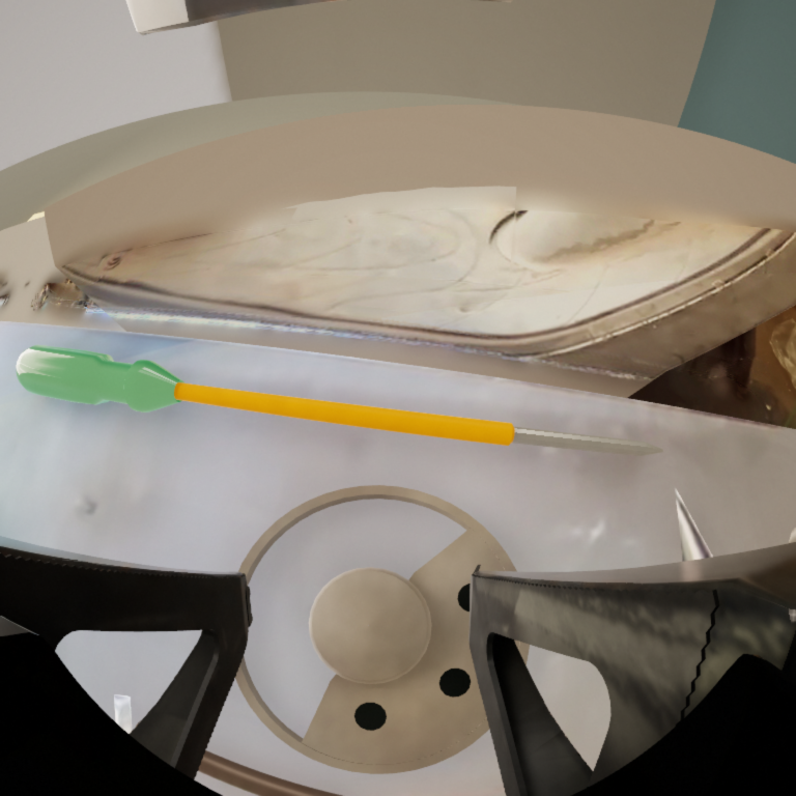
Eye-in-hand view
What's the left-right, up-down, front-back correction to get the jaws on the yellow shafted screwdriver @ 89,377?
left by 112 mm, up by 54 mm and forward by 46 mm
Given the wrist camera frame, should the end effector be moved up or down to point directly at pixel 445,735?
down
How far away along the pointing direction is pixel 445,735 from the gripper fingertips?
5 mm
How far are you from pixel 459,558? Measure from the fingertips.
41 mm
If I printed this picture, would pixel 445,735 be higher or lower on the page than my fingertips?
lower
